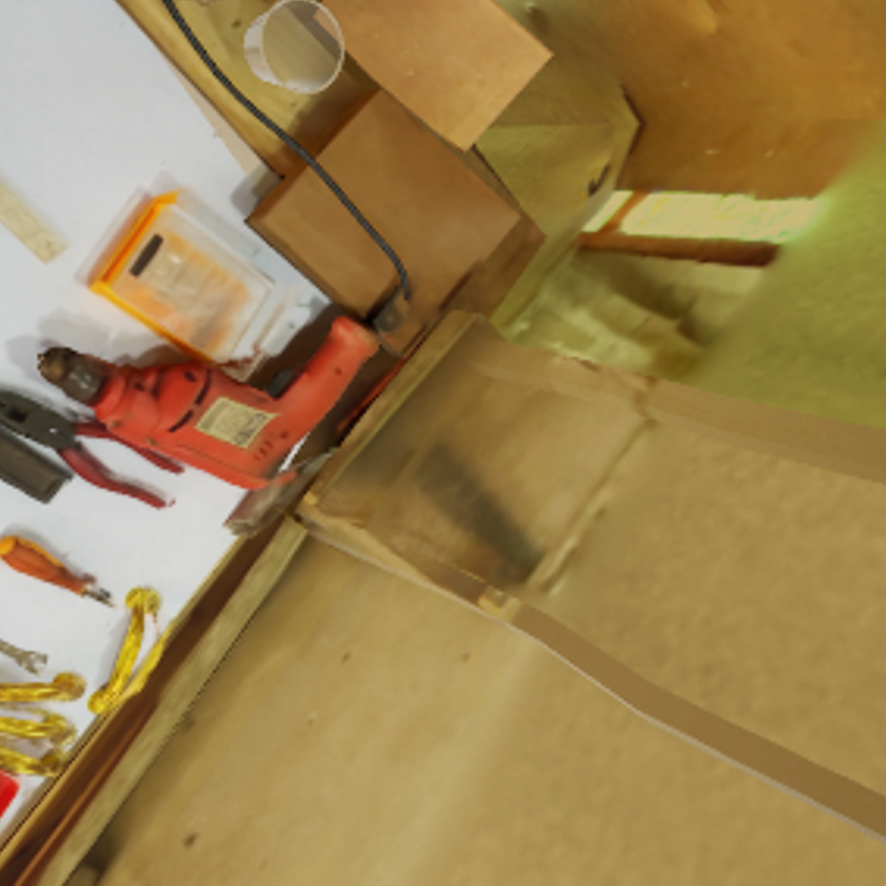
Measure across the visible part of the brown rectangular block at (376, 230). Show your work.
Physical size ≈ 18.7 cm
Endpoints: (322, 292), (448, 150)
Size in the image = √((448 - 322)² + (292 - 150)²) = 190 px
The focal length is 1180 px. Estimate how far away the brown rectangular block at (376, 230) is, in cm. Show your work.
Distance = focal length × physical size / size in the image = 1180 × 18.7 / 190 = 116.1 cm
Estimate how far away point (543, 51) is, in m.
0.962
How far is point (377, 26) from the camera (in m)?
1.009
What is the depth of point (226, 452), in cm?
101.4
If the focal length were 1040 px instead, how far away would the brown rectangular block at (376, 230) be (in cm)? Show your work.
Distance = focal length × physical size / size in the image = 1040 × 18.7 / 190 = 102.4 cm
